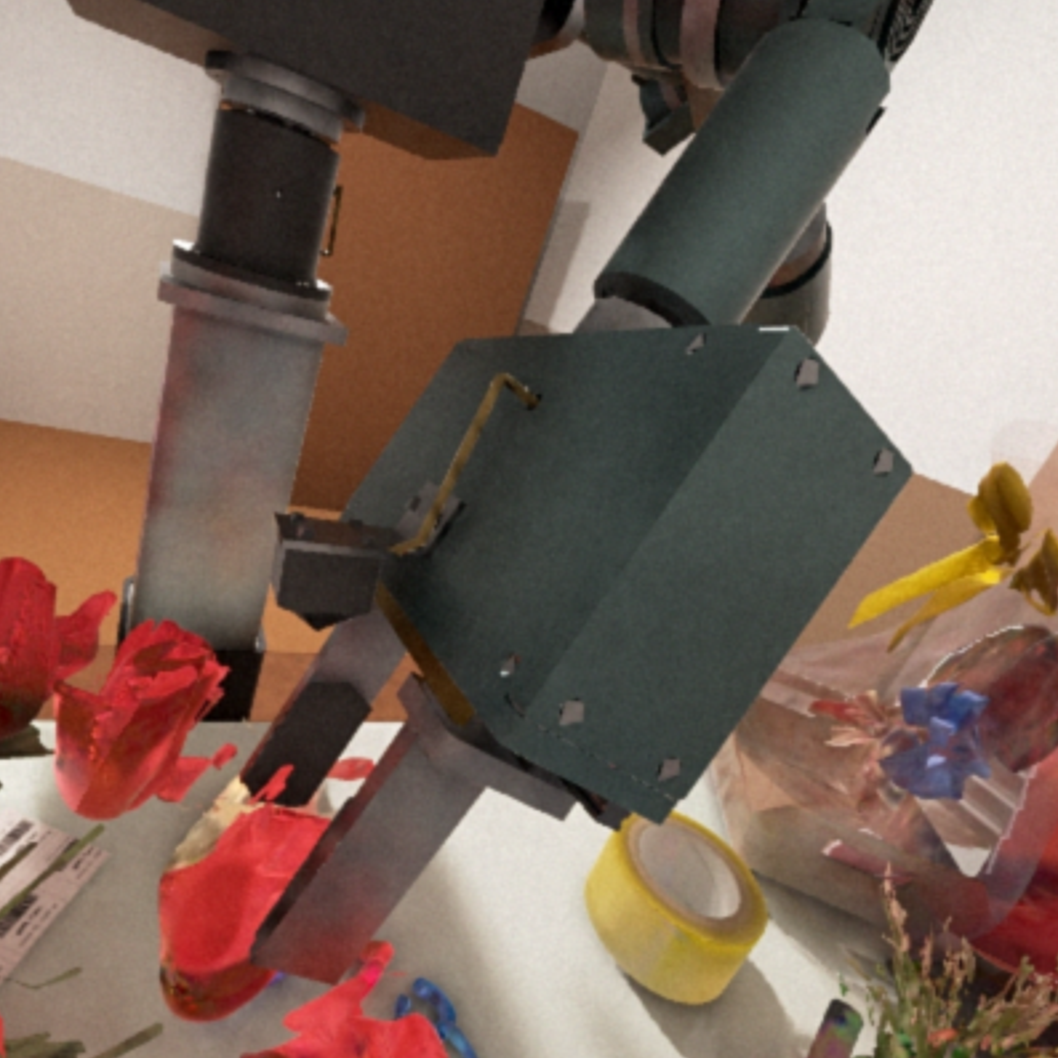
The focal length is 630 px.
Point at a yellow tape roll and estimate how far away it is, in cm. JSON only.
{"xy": [670, 942], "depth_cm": 43.2}
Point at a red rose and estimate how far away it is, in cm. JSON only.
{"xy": [17, 667], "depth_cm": 22.6}
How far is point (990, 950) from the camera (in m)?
0.510
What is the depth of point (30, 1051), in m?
0.186
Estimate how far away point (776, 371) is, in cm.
10.1
